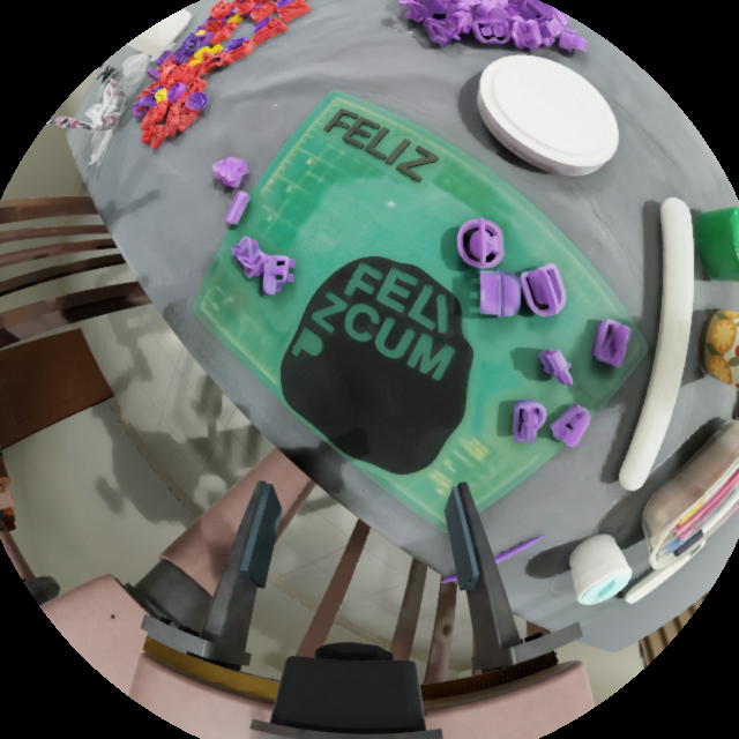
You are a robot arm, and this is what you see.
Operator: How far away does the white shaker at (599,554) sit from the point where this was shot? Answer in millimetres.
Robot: 150mm
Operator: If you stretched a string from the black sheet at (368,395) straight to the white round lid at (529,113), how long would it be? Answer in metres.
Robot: 0.219m
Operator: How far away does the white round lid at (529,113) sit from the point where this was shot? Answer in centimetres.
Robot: 9.9cm
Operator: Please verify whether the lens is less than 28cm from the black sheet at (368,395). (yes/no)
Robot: yes
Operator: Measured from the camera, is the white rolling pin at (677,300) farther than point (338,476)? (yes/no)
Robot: no
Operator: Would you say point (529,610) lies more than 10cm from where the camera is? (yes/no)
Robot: yes
